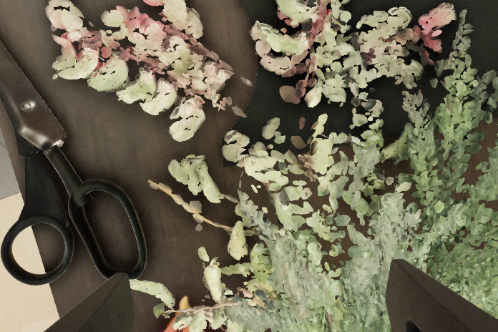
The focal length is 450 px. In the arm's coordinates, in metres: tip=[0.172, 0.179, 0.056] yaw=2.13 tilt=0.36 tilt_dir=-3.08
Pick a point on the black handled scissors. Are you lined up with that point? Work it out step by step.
Black handled scissors: pixel (43, 190)
Where the gripper would land: (209, 177)
Gap right in the picture ≈ -0.090 m
Gap up in the picture ≈ -0.005 m
Picture right, in the arm's axes = (cos(yaw), sin(yaw)) = (cos(2.13), sin(2.13)) = (-0.531, 0.848)
Picture up, in the arm's axes = (-sin(yaw), cos(yaw)) = (-0.848, -0.531)
Move = gap right · picture right + gap up · picture up = -0.090 · (-0.531, 0.848) + (-0.005) · (-0.848, -0.531) = (0.052, -0.074) m
Goal = tip + move = (0.172, 0.179) + (0.052, -0.074) = (0.224, 0.105) m
Length of the move = √(0.052² + (-0.074)²) = 0.090 m
Lined up (within 0.02 m)? 0.090 ≥ 0.02, so no
